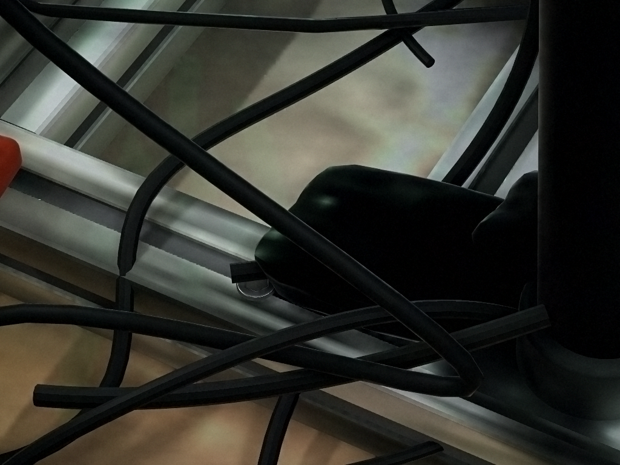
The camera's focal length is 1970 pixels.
Looking through the camera, the black cable located at x=343, y=262 is about 0.49 m away.
Seen from the camera, pixel x=95, y=22 lies at a depth of 0.66 m.
Between the black cable located at x=343, y=262 and pixel x=89, y=390, the distance is 0.09 m.
A straight line from pixel x=432, y=53 to pixel x=95, y=22 would be 0.12 m long.
